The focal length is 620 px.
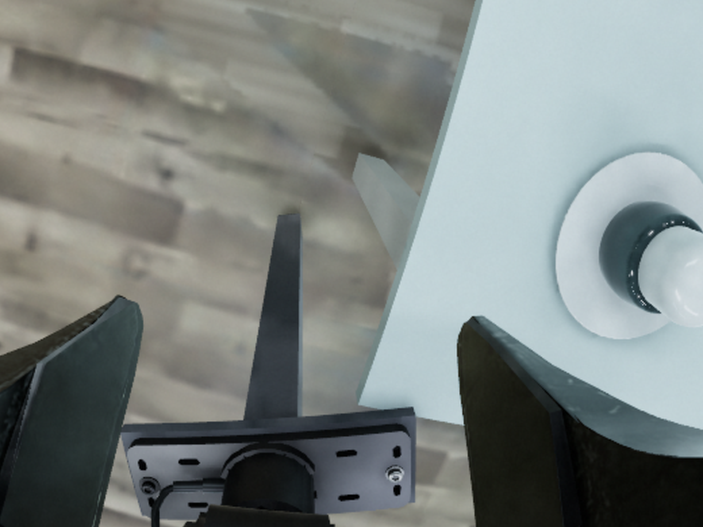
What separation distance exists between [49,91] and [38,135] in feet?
0.296

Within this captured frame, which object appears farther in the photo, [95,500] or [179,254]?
[179,254]

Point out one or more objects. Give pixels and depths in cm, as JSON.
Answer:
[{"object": "small dark pot", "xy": [625, 265], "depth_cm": 36.4}]

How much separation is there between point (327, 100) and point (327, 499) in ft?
2.649

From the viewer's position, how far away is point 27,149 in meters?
1.060

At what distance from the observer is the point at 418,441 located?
51.85 inches

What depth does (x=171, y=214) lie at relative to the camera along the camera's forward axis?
1123mm

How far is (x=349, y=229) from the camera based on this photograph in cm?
116.0

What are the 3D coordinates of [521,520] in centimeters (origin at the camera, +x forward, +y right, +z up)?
(10.1, 3.1, -4.6)

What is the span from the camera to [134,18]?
3.304ft

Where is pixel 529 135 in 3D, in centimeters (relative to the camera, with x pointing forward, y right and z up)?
(38.0, 11.6, 8.0)

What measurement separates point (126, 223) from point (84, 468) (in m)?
1.085

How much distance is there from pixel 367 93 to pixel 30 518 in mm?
1063

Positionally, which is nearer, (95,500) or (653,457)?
(653,457)

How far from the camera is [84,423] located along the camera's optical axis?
0.110m

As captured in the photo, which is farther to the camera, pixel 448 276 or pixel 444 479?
pixel 444 479

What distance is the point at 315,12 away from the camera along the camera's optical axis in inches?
40.72

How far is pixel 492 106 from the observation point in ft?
1.222
